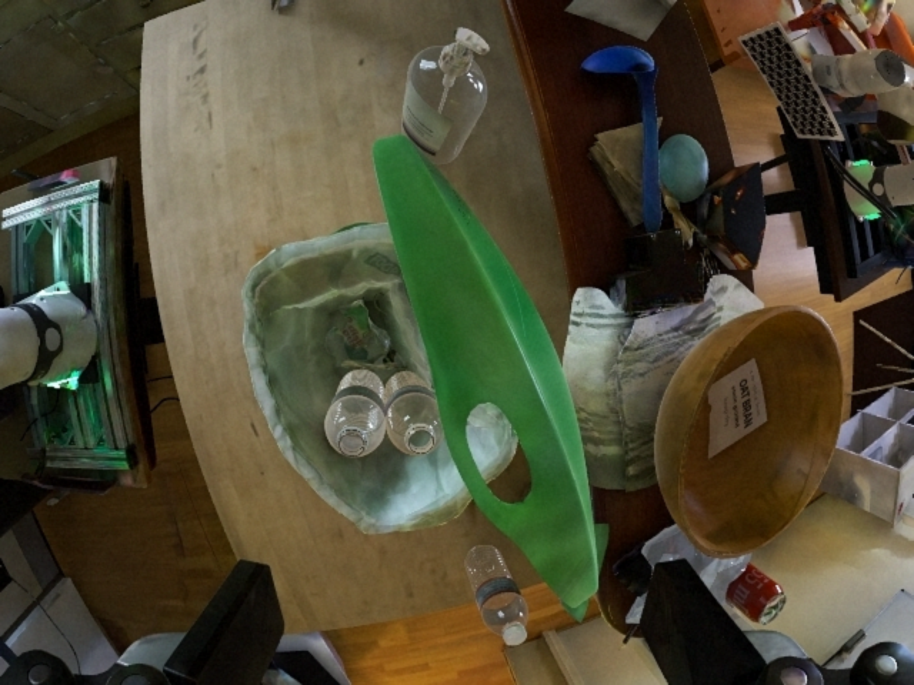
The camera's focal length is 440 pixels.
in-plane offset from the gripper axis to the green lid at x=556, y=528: Right by 4.0 centimetres; down by 3.4 centimetres
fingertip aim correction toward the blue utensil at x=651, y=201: Right by 20.0 centimetres; up by 15.3 centimetres
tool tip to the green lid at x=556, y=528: 8.8 centimetres
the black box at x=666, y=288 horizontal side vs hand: Right
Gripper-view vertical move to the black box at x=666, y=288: Up
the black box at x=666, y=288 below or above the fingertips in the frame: Above
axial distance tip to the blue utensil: 34.0 centimetres
